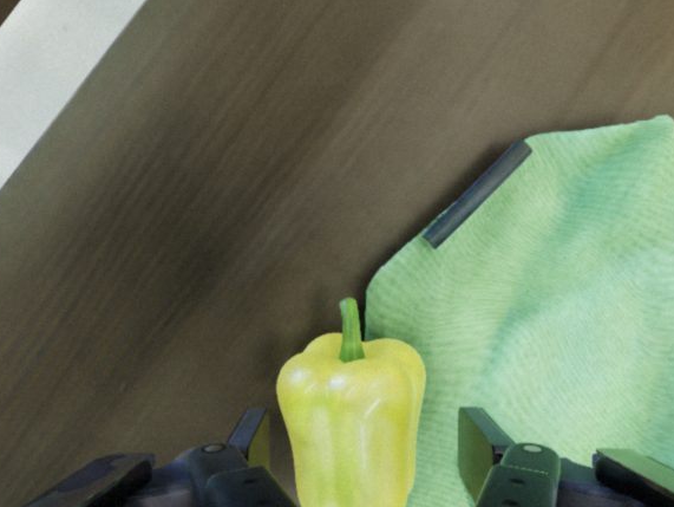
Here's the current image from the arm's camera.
What's the camera depth reading for the yellow pepper at pixel <341, 431>? approximately 15 cm
What's the camera depth reading for the spot at pixel <463, 305>? approximately 19 cm
What's the camera depth reading for the spot at pixel <259, 17>? approximately 19 cm
What's the camera depth reading for the spot at pixel <99, 88>? approximately 19 cm
What's the camera depth reading for the spot at pixel <648, 378>? approximately 17 cm
What's the camera depth reading for the spot at pixel <211, 293>? approximately 19 cm
Report the depth value at the spot at pixel <459, 206>. approximately 18 cm
What is the distance between the camera and the spot at pixel <524, 143>? approximately 18 cm
